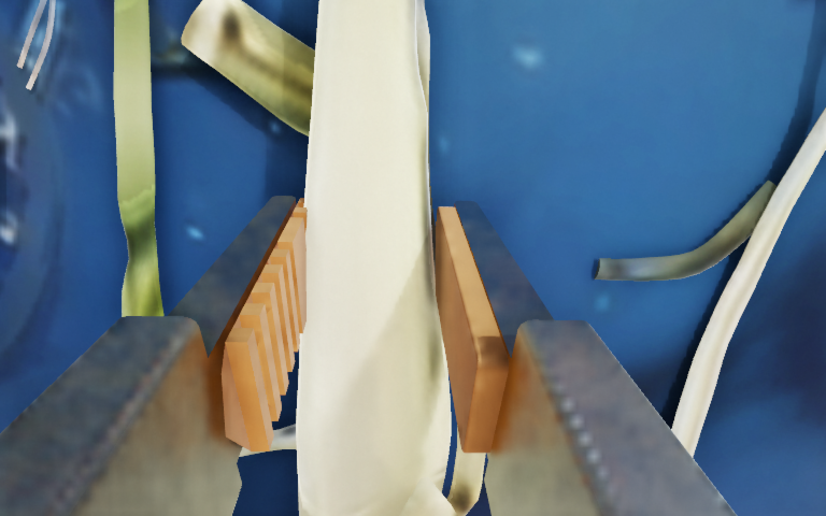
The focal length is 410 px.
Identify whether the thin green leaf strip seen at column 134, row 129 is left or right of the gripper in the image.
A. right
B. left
B
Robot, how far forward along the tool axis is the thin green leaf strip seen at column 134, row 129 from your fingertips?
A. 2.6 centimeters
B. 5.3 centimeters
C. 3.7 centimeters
A
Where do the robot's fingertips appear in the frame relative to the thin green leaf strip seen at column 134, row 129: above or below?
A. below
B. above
A
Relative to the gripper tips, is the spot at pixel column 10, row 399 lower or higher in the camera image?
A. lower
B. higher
A
